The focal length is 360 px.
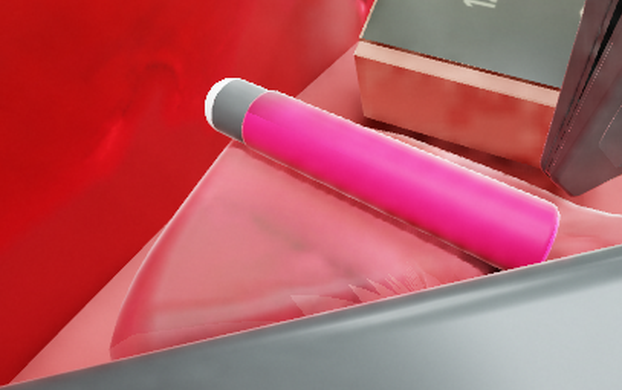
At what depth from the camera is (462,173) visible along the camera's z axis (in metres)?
0.073

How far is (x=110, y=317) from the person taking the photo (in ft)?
0.392

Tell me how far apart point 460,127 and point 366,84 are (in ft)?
0.166

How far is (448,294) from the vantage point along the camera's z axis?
0.135 ft

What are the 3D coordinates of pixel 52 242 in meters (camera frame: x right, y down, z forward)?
(-0.065, 0.011, 0.105)

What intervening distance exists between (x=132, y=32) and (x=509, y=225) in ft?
0.349

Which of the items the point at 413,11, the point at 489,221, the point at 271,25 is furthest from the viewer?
the point at 271,25

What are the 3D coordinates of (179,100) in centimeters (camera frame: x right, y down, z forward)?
(-4.4, -3.3, 12.7)

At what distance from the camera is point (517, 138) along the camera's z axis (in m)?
0.154

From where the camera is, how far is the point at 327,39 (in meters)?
0.227

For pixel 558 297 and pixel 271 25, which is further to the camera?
pixel 271 25

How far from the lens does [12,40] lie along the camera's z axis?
0.263 feet

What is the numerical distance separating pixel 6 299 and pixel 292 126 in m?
0.080

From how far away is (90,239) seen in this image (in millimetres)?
115

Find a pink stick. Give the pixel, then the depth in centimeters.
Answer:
(425, 201), 7.2 centimeters

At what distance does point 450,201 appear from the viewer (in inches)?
2.77

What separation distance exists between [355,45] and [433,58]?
0.508ft

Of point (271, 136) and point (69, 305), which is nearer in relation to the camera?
point (271, 136)
